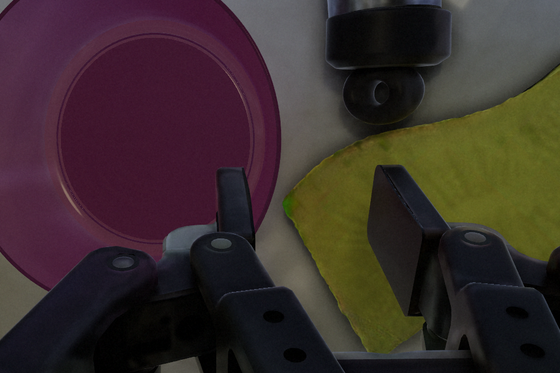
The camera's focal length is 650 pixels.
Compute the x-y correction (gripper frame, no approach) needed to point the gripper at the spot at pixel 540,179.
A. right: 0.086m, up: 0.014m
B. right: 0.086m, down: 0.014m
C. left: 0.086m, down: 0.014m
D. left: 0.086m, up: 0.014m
B.
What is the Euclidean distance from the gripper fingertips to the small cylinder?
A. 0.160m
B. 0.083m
B.
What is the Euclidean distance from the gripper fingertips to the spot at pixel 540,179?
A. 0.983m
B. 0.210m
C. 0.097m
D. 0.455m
C.
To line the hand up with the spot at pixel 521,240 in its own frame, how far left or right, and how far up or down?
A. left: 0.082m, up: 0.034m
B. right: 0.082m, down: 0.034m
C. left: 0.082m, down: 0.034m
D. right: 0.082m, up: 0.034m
B.
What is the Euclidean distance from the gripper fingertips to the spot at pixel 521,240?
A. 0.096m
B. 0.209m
A.
